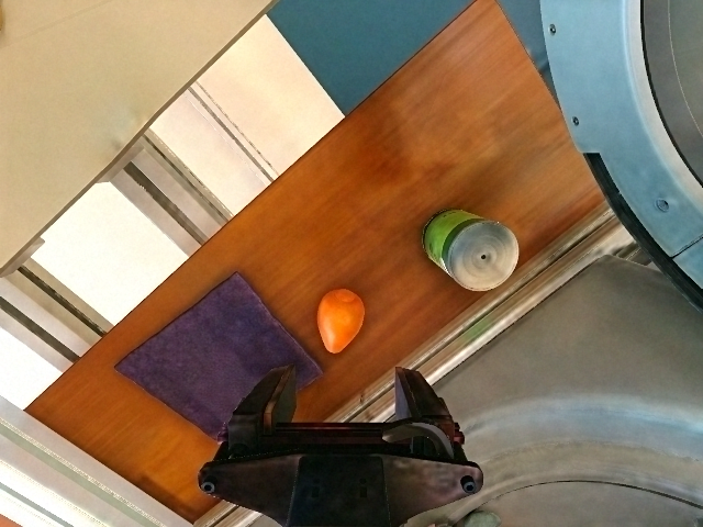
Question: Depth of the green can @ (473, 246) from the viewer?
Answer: Approx. 21.4 cm.

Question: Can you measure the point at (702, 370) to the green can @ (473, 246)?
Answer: Approx. 11.2 cm.

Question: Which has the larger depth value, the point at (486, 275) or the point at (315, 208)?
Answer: The point at (315, 208).

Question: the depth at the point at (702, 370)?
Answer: Approx. 15.5 cm.

